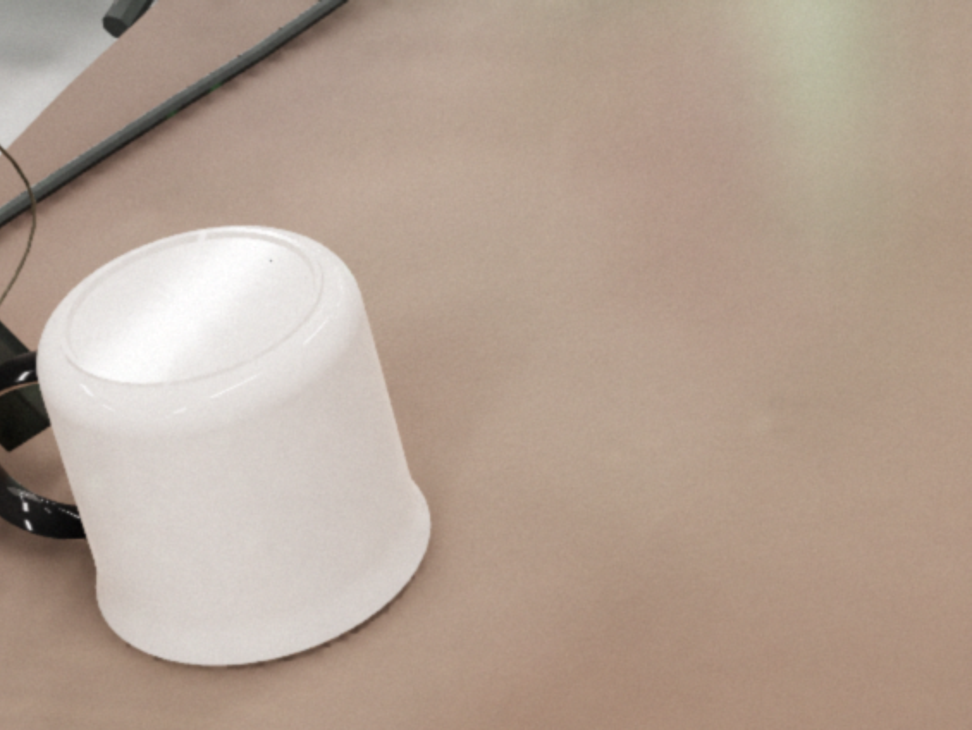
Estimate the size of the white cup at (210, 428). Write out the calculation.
Real span ≈ 11.6 cm
Edges: (72, 290), (385, 604)
Apparent span = √((385 - 72)² + (604 - 290)²) = 443 px
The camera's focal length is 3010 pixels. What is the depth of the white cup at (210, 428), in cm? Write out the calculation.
Depth = focal length · real span / apparent span = 3010 · 11.6 / 443 = 78.8 cm
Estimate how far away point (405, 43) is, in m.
1.041
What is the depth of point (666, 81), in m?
0.984
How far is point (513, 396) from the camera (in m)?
0.857
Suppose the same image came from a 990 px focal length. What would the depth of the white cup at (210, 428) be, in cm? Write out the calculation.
Depth = focal length · real span / apparent span = 990 · 11.6 / 443 = 25.9 cm
